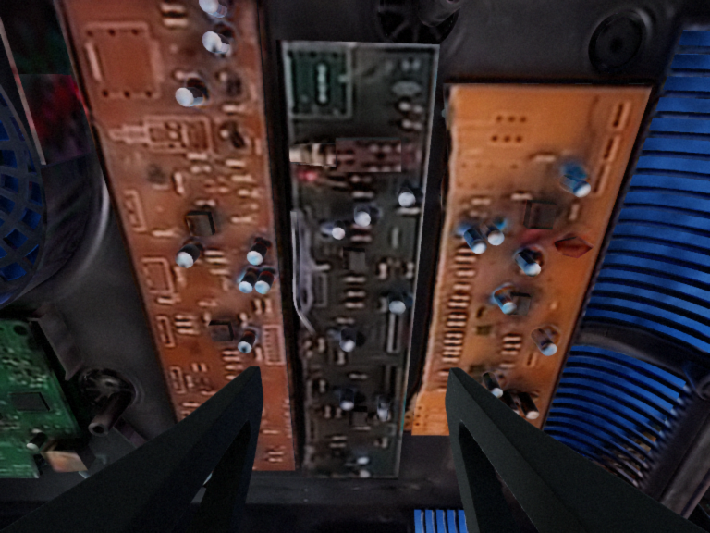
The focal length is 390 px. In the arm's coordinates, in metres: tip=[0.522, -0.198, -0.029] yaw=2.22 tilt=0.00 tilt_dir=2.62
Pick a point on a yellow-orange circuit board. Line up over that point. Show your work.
Yellow-orange circuit board: pixel (511, 233)
Spot straight below the gripper: (354, 306)
Gap right in the image ~ 0.056 m
Gap up in the image ~ 0.031 m
Image right, in the arm's axes = (cos(yaw), sin(yaw)) = (cos(2.22), sin(2.22)) = (-0.605, 0.797)
Image up, in the arm's axes = (-sin(yaw), cos(yaw)) = (-0.797, -0.605)
Move = gap right * image right + gap up * image up = 0.056 * (-0.605, 0.797) + 0.031 * (-0.797, -0.605) = (-0.059, 0.026) m
Target = tip + move = (0.522, -0.198) + (-0.059, 0.026) = (0.463, -0.172) m
Distance to move = sqrt((-0.059)**2 + 0.026**2) = 0.064 m
Lined up before the move (within 0.02 m)? 0.064 >= 0.02, so no
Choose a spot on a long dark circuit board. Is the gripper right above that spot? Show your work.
Long dark circuit board: pixel (336, 267)
Spot straight below the gripper: (354, 306)
Gap right in the image ~ -0.007 m
Gap up in the image ~ 0.017 m
Image right, in the arm's axes = (cos(yaw), sin(yaw)) = (cos(2.22), sin(2.22)) = (-0.605, 0.797)
Image up, in the arm's axes = (-sin(yaw), cos(yaw)) = (-0.797, -0.605)
Move = gap right * image right + gap up * image up = -0.007 * (-0.605, 0.797) + 0.017 * (-0.797, -0.605) = (-0.009, -0.016) m
Target = tip + move = (0.522, -0.198) + (-0.009, -0.016) = (0.513, -0.214) m
Distance to move = sqrt((-0.009)**2 + (-0.016)**2) = 0.018 m
Lined up (within 0.02 m)? 0.018 < 0.02, so yes
